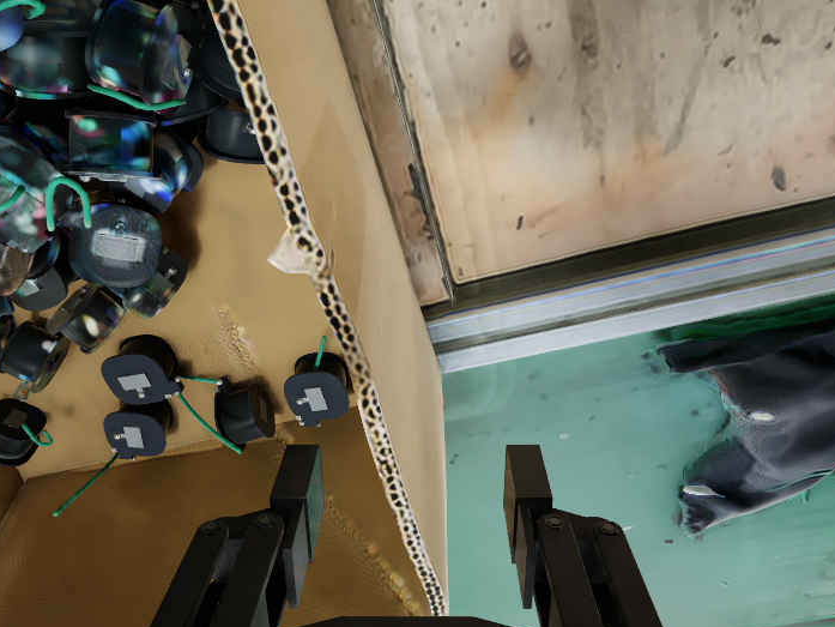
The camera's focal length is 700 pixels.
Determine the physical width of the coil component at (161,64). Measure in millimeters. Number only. 38
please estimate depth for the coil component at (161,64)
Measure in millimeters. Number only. 231
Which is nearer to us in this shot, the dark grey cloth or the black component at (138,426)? black component
